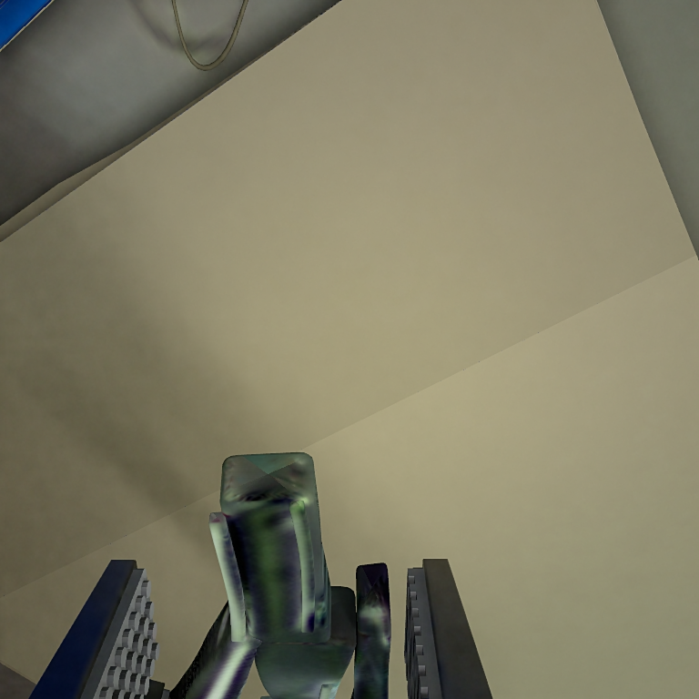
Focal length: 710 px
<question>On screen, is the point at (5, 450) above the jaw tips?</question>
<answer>Yes.</answer>
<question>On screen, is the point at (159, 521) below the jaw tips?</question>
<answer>No.</answer>
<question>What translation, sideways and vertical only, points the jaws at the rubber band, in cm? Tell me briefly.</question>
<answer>Just 2.3 centimeters left and 10.2 centimeters up.</answer>
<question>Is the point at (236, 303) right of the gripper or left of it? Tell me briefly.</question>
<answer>My answer: left.</answer>
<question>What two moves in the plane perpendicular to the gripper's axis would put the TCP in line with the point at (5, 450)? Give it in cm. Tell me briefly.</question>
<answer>Shift 13.2 centimeters left and 5.6 centimeters down.</answer>
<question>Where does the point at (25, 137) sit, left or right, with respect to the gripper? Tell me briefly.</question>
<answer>Left for the point at (25, 137).</answer>
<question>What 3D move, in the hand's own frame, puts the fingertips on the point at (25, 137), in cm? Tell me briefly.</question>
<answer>You'd move 9.4 centimeters left, 7.3 centimeters up and 13.7 centimeters forward.</answer>
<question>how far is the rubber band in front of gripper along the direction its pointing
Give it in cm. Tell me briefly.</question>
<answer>About 13.0 centimeters, forward only.</answer>
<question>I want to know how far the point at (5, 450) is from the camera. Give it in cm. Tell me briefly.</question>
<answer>Approximately 30.1 centimeters.</answer>
